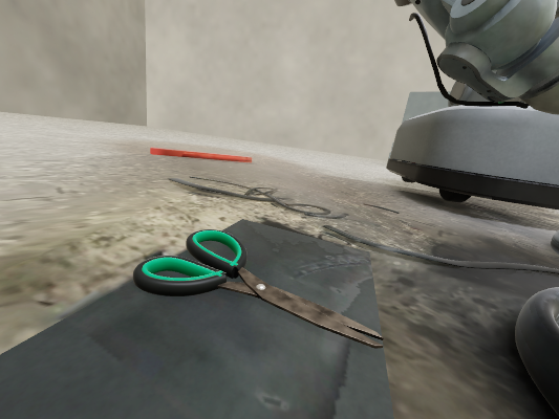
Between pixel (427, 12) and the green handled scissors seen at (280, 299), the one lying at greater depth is pixel (427, 12).
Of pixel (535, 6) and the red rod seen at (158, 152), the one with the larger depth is the red rod seen at (158, 152).
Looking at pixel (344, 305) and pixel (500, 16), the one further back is pixel (500, 16).
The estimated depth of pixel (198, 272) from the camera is 19 centimetres.
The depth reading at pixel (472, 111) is 58 centimetres.
